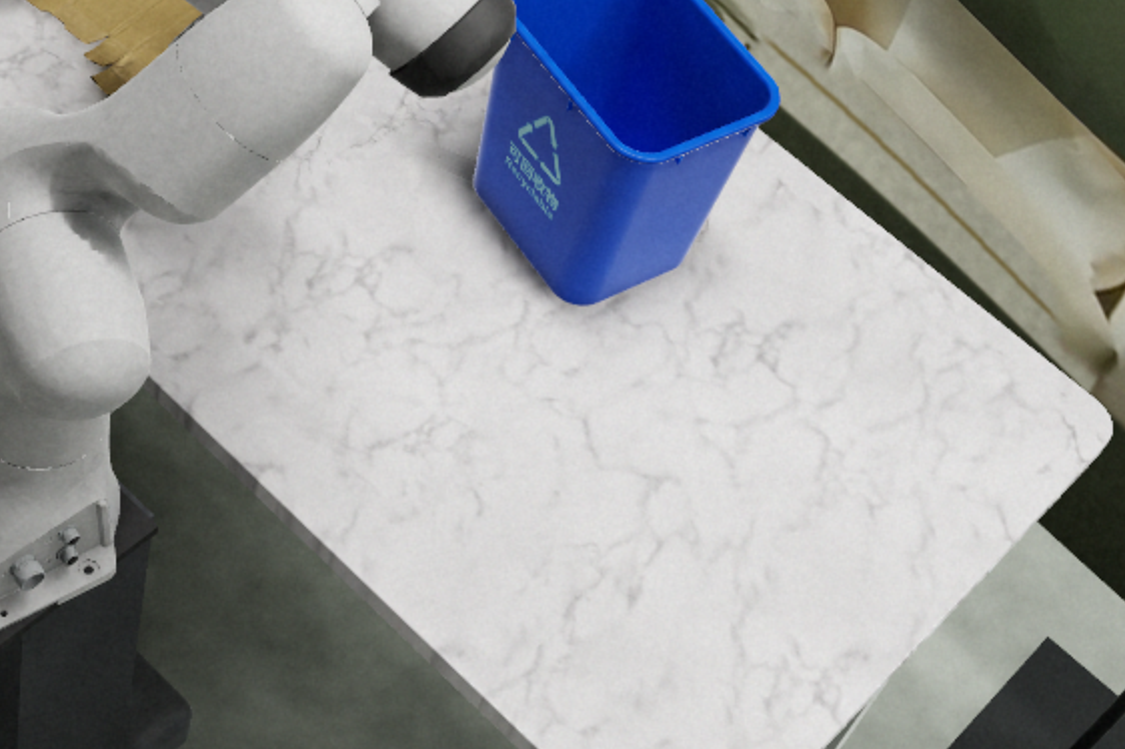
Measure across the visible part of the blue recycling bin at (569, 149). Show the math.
True size ~ 29.4 cm
Opposite edges: (492, 212), (716, 14)
Apparent size = sqrt((716 - 492)**2 + (212 - 14)**2) = 299 px
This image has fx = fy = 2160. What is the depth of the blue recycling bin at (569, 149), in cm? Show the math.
Distance = focal length * true size / apparent size = 2160 * 29.4 / 299 = 212.4 cm
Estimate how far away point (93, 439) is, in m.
1.679
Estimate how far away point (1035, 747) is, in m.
2.718
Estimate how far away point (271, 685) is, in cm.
256.8
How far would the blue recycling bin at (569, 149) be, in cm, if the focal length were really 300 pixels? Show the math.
Distance = focal length * true size / apparent size = 300 * 29.4 / 299 = 29.5 cm
